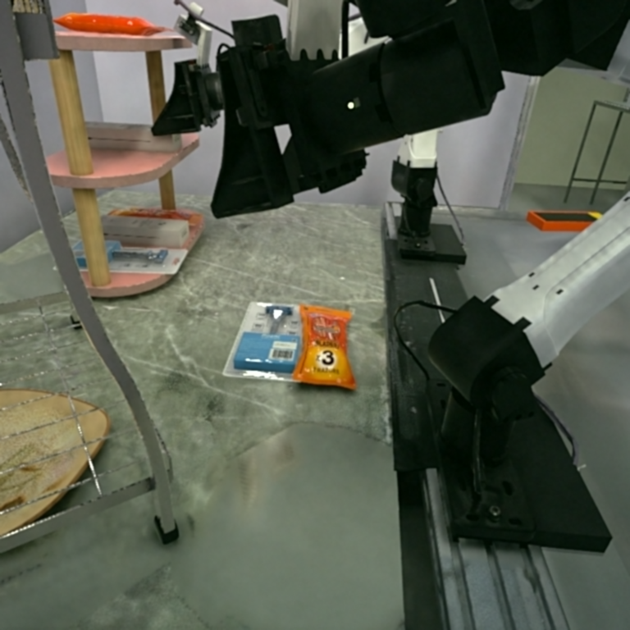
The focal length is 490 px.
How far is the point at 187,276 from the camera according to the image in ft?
2.78

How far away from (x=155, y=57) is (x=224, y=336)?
0.59 m

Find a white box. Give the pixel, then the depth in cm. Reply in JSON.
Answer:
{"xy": [111, 130], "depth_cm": 79.1}

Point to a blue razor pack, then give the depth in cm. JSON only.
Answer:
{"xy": [120, 262], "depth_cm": 81.9}

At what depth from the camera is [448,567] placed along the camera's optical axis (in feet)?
1.31

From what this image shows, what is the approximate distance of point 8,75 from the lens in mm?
203

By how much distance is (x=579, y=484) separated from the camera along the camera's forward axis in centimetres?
45.6

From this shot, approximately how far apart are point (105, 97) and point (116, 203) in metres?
0.28

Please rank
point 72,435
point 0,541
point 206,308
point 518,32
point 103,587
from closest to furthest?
point 518,32, point 0,541, point 103,587, point 72,435, point 206,308

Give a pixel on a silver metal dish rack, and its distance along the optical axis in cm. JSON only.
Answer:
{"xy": [21, 36], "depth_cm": 21.3}

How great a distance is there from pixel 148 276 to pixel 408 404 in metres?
0.46

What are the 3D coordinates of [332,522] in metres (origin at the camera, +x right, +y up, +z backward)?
(0.016, -0.184, -0.432)

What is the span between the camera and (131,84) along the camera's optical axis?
3.950 ft

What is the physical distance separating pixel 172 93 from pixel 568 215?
94.3 cm

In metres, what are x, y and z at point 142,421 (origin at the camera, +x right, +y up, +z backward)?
(-0.116, -0.072, -0.329)

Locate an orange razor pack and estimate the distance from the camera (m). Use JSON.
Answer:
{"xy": [331, 361], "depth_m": 0.605}

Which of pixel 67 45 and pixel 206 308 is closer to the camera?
pixel 67 45

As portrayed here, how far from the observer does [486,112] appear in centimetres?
28.6

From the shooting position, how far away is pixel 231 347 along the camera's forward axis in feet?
2.18

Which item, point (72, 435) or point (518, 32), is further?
point (72, 435)

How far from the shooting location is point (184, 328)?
2.298 feet
